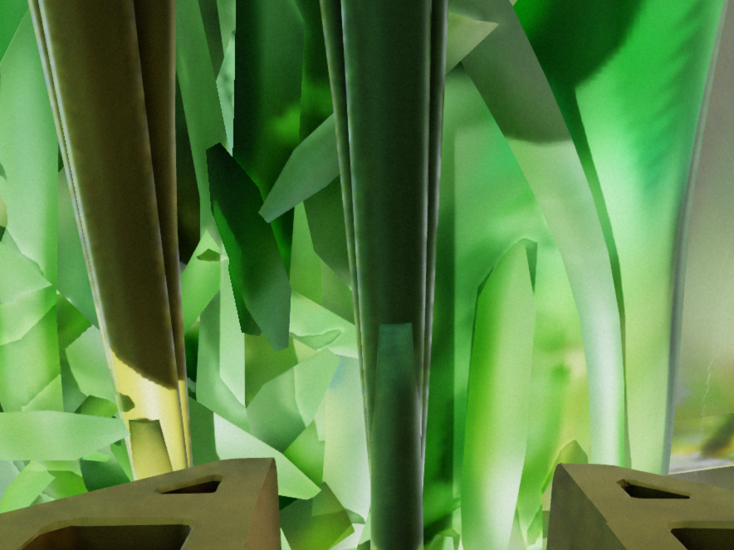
Question: how far away is the point at (692,129) from the camera in this shot
Use a full sentence.
Answer: The camera sees the point at (692,129) at a depth of 14.9 cm.

Question: Who's farther from the camera here, the point at (340,471) or the green onion stalk at (124,126)? Use a full sentence.
Answer: Looking at the point at (340,471) and the green onion stalk at (124,126), the one further back is the point at (340,471).

Question: Need to know if the point at (196,76) is further from the camera than the point at (418,173). (yes/no)
Answer: yes

Question: Measure the straight-line distance from the green onion stalk at (124,126) to the point at (196,76). Use a full sentence.
Answer: The distance from the green onion stalk at (124,126) to the point at (196,76) is 2.7 cm.

Question: Estimate the camera's range to the point at (574,51). Use a full sentence.
Answer: From the lens, the point at (574,51) is about 11.8 cm away.

Question: How far is it from the point at (320,264) over to the point at (340,471)? Use a full sentence.
Answer: The real-world distance between the point at (320,264) and the point at (340,471) is approximately 3.7 cm.

Question: I'm wondering how far the point at (418,173) is from the point at (23,208). Use a full sentence.
Answer: Measured in 3D, the distance from the point at (23,208) to the point at (418,173) is 4.2 cm.

